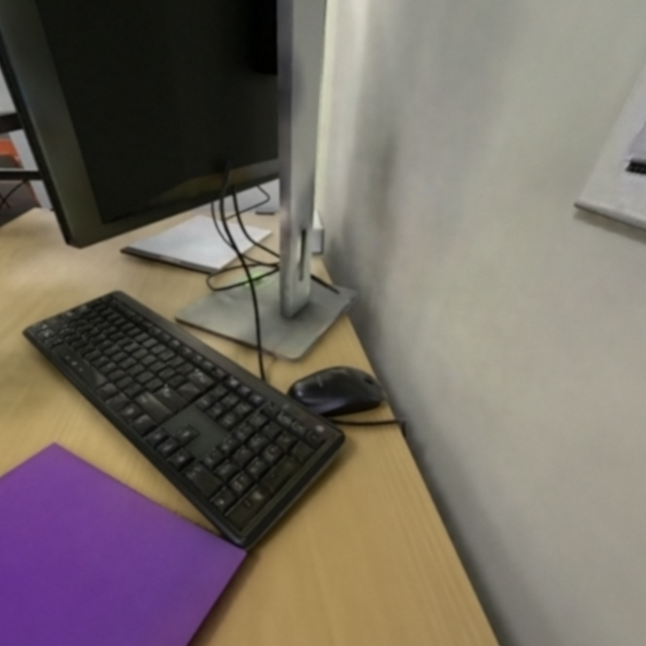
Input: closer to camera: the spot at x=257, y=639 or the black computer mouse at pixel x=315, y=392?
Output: spot at x=257, y=639
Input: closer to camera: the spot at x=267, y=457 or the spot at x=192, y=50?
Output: spot at x=267, y=457
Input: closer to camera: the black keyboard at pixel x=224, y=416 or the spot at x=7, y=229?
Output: black keyboard at pixel x=224, y=416
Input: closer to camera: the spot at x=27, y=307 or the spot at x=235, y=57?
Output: spot at x=235, y=57
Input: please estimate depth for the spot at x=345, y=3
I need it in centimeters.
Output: 85.9
